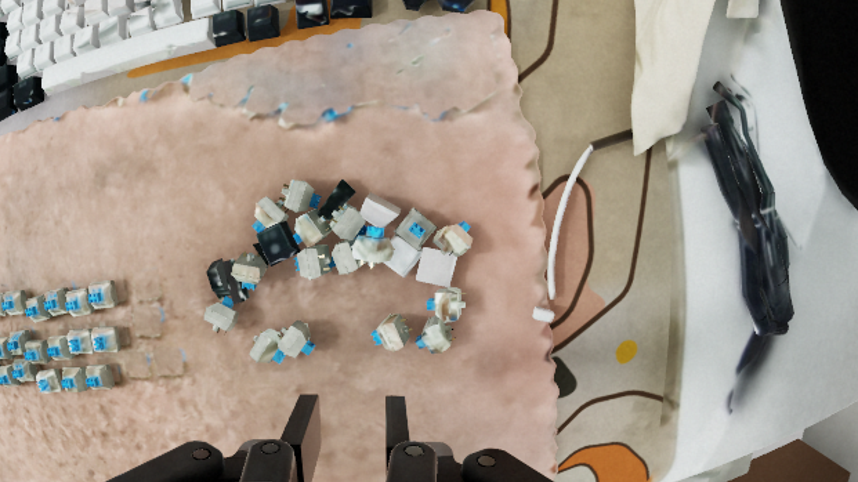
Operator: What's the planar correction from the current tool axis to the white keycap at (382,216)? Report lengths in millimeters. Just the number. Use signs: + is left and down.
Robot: -10, -70
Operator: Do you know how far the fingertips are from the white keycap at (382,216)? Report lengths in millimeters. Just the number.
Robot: 91
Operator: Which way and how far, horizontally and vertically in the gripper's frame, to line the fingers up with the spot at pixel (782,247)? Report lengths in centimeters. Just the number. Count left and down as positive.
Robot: -25.2, -6.1
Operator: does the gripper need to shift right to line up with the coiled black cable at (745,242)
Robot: Yep
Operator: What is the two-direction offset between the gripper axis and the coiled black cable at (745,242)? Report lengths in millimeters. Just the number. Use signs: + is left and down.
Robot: -223, -62
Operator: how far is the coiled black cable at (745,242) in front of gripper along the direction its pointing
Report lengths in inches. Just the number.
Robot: 2.5
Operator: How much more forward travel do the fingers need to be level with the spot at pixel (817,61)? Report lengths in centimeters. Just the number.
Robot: 2.0
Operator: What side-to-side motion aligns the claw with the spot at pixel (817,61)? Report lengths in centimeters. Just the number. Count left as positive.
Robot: -24.8
